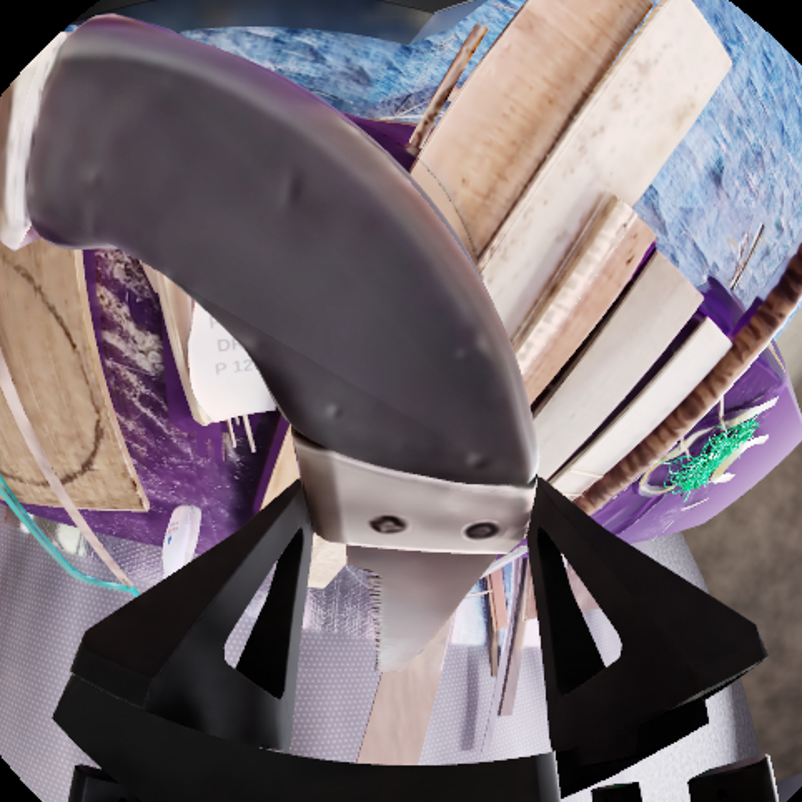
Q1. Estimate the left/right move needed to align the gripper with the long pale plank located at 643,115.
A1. Should be 11 cm to the right.

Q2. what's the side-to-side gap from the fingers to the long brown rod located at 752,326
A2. Best guess: 29 cm to the right.

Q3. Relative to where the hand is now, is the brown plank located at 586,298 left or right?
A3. I'd say right.

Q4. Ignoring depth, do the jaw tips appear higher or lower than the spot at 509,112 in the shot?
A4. In the shot, the jaw tips appear lower than the spot at 509,112.

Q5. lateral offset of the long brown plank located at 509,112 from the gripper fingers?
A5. That's 4 cm to the right.

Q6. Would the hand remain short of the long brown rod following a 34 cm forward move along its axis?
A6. no

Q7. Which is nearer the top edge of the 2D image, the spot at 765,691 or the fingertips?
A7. The fingertips are closer to the top edge than the spot at 765,691.

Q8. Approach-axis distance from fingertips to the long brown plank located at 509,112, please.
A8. The long brown plank located at 509,112: 11 cm.

